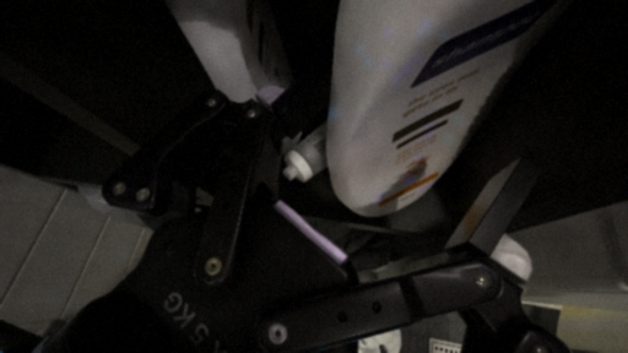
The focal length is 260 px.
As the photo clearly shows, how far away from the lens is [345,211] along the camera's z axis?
215 mm

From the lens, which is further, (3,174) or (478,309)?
(3,174)

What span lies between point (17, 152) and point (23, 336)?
0.249 meters

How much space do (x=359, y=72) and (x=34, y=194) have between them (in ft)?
1.276

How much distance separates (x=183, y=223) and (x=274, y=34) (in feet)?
0.566

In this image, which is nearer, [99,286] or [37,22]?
[37,22]

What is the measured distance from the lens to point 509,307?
0.070m

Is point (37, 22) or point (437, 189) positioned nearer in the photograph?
point (37, 22)

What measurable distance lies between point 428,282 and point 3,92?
361 mm

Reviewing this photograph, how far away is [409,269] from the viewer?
40.4 cm

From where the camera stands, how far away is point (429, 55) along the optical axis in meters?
0.071

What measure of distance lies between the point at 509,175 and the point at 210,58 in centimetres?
13.3

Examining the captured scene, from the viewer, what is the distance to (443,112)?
0.128 meters

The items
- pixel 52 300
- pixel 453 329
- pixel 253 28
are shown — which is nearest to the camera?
pixel 253 28

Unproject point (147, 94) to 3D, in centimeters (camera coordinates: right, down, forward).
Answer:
(-8.7, -4.3, 13.4)

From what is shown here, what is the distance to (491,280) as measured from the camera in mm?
69

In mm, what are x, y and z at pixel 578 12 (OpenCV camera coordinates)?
(108, -67, 104)

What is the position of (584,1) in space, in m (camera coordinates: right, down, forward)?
(0.108, -0.070, 0.102)

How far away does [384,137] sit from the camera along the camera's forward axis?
11.9 cm

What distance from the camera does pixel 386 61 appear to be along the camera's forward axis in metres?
0.068

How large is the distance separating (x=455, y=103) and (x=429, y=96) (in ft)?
0.094

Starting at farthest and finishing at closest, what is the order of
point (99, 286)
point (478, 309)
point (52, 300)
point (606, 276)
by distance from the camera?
point (99, 286)
point (52, 300)
point (606, 276)
point (478, 309)

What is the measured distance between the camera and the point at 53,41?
9.1cm
